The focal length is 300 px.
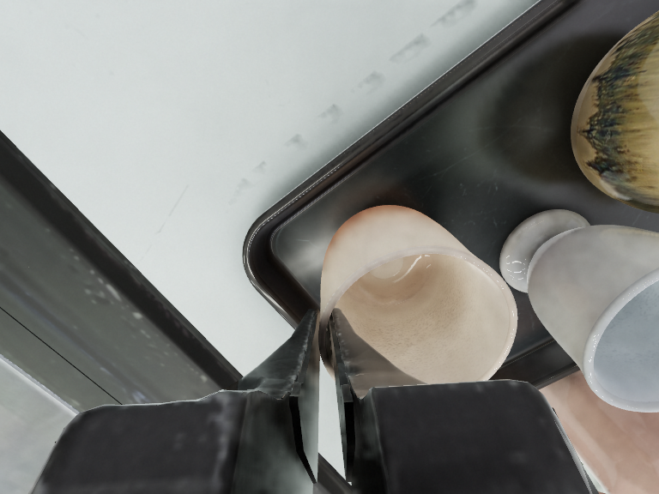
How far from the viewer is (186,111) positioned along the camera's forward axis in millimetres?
183

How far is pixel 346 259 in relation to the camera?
0.138m

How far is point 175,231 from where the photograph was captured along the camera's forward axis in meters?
0.212

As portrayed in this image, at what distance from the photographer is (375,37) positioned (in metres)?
0.167

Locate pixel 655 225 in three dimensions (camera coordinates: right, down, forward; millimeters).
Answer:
(234, -15, 205)

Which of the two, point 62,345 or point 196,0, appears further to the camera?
point 62,345

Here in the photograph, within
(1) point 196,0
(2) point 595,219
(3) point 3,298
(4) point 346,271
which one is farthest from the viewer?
(3) point 3,298

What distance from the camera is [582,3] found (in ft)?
0.517

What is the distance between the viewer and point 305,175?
0.645 feet

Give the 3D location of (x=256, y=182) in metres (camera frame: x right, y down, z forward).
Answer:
(-0.047, -0.043, 0.199)

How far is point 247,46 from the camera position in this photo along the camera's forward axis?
0.557 feet

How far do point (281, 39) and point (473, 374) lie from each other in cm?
20.6

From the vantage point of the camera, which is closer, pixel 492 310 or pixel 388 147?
pixel 492 310

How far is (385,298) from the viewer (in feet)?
0.699

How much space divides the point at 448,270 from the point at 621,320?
10.8 cm

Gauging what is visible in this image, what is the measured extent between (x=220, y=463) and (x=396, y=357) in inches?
6.30

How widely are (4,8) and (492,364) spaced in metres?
0.312

